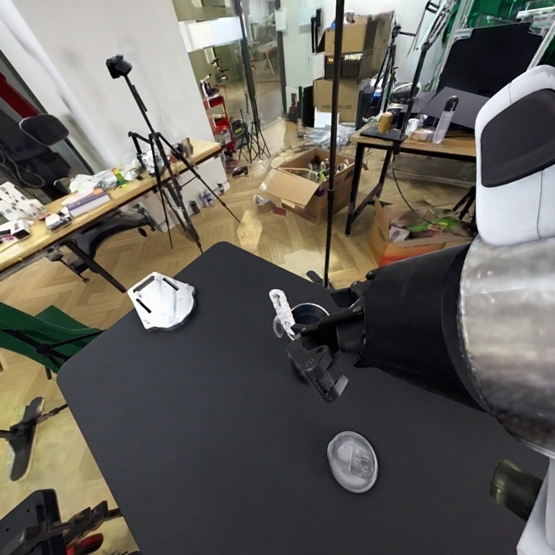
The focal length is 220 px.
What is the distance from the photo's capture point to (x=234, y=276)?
788 millimetres

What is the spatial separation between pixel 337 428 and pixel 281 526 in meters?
0.188

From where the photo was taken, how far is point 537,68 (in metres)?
0.071

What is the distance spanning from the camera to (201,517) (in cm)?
40.3

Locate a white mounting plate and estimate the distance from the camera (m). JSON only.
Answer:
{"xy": [175, 311], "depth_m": 0.689}

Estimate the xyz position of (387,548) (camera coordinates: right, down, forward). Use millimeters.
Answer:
(181, 446, 354)

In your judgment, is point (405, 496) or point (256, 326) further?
point (256, 326)

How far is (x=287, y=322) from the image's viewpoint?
344 mm

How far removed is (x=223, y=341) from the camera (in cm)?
62.7

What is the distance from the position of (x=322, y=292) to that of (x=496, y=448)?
48.1cm

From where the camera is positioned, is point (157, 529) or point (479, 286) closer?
point (479, 286)

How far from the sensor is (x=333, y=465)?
423mm

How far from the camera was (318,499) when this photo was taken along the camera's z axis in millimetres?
399

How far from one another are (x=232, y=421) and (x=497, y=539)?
0.491m

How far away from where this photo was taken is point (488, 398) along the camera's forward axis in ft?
0.218

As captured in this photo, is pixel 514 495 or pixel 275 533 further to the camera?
pixel 275 533

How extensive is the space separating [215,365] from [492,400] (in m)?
0.604

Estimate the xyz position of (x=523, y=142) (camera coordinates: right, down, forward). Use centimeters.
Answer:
(8.1, -4.4, 7.1)
